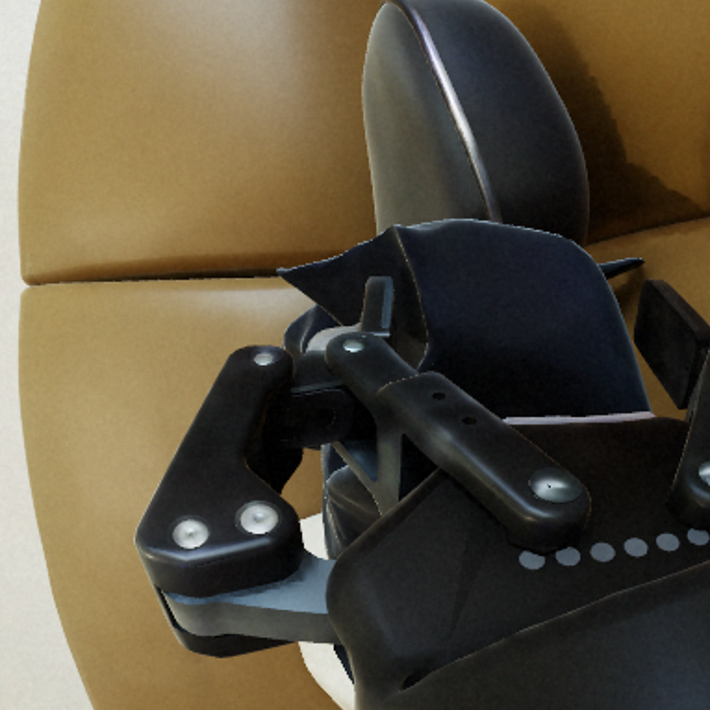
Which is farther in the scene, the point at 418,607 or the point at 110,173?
the point at 110,173

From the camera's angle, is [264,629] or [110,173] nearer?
[264,629]

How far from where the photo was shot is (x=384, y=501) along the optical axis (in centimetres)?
10.9

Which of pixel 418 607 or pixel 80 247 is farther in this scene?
pixel 80 247

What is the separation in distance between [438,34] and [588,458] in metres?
0.174

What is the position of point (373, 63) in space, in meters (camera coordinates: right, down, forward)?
(0.008, -0.150, 0.261)

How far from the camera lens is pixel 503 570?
0.224 feet

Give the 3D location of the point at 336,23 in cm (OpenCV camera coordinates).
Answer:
(-1.9, -26.6, 39.4)

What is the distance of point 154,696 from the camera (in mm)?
460

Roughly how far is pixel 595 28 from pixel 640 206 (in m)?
0.084

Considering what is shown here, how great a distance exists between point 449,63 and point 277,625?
0.618ft

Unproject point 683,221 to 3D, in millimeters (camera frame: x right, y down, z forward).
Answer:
(150, -56, 218)

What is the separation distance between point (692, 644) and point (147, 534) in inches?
2.58

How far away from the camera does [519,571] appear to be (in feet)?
0.222

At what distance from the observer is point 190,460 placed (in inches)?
3.36

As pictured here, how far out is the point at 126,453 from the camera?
433 millimetres

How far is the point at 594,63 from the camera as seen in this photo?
0.674 feet

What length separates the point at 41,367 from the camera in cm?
45.6

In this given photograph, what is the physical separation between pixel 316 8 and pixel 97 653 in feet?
2.082

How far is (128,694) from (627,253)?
23.02 inches

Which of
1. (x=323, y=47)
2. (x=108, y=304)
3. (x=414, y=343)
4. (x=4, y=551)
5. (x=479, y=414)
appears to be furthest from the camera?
(x=4, y=551)

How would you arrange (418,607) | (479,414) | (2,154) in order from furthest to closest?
(2,154) > (479,414) > (418,607)

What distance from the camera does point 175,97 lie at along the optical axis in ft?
1.297
